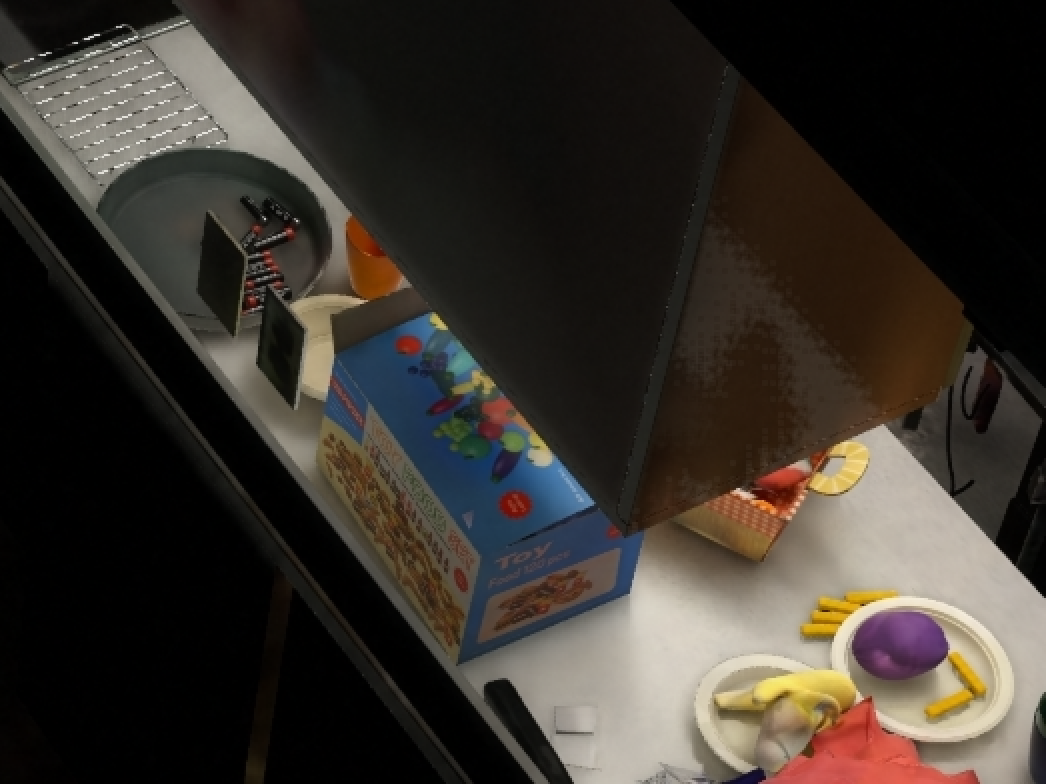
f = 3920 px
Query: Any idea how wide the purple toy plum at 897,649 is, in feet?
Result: I'd put it at 0.2 ft.
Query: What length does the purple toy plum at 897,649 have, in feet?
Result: That's around 0.3 ft.
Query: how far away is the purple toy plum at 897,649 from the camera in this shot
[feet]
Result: 12.4 ft.
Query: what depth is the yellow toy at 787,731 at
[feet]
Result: Estimated at 12.2 ft.
